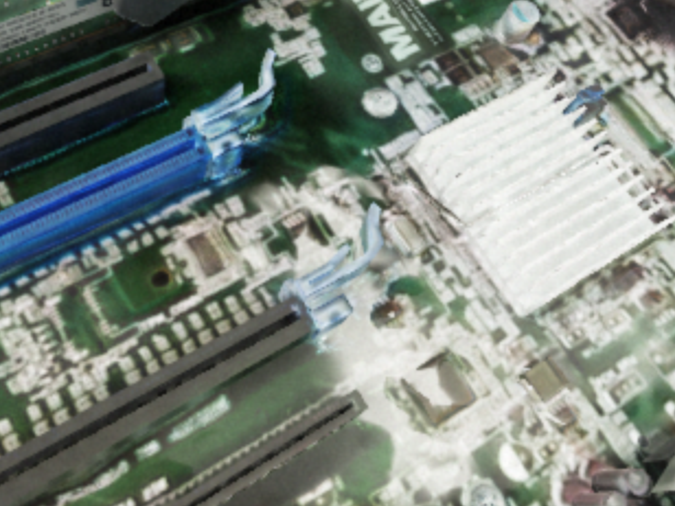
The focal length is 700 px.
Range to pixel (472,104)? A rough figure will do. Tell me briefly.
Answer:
The depth is 0.17 metres.
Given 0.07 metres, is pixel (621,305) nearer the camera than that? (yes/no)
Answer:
No.
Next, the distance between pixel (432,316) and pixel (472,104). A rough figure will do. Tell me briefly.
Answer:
Looks like 0.06 metres.
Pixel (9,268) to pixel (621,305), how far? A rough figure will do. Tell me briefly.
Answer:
My estimate is 0.13 metres.
